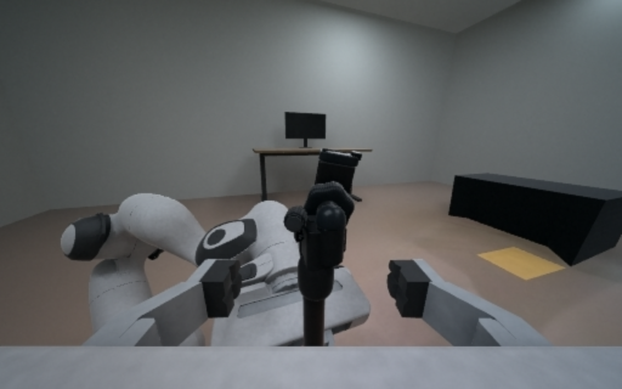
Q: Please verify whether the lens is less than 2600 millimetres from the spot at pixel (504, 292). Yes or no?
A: yes
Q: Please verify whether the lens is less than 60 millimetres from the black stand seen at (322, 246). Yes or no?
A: no
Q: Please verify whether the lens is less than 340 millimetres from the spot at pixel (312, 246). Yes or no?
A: yes
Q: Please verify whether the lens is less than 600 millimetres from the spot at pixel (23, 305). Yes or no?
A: no
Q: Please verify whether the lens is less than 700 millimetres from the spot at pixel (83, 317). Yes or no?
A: no
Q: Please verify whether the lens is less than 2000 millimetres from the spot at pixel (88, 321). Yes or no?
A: yes
